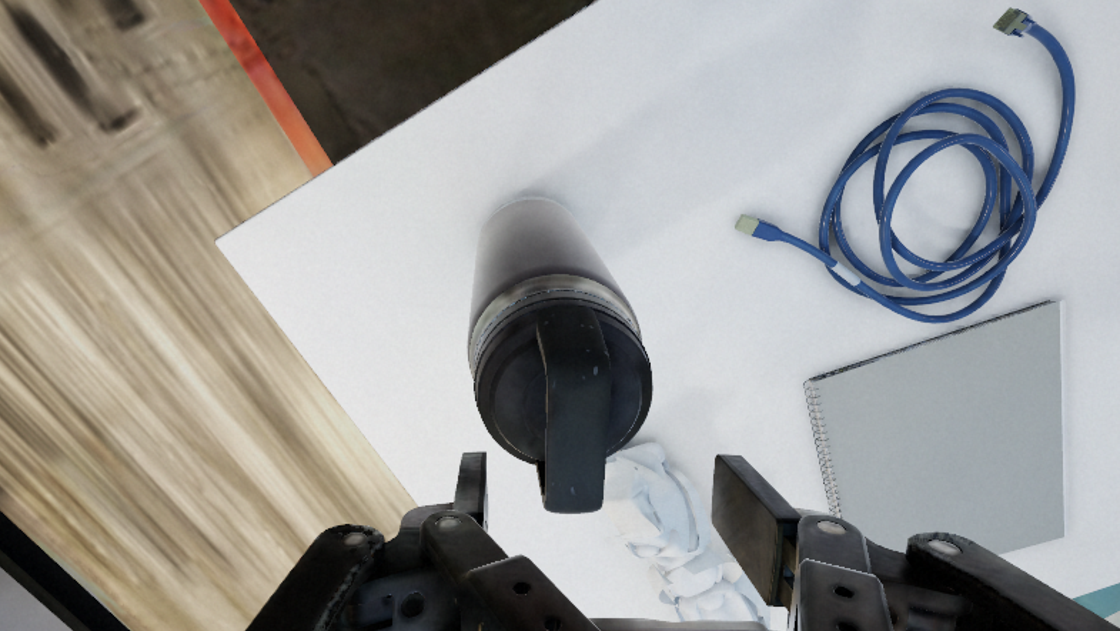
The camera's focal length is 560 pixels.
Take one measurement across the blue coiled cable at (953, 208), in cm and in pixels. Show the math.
Actual span ≈ 15.1 cm
Edges: (886, 121), (1004, 274)
Apparent span = √((1004 − 886)² + (274 − 121)²) = 193 px
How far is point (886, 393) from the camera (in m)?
0.490
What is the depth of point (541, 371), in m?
0.220
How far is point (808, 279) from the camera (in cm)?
45.9
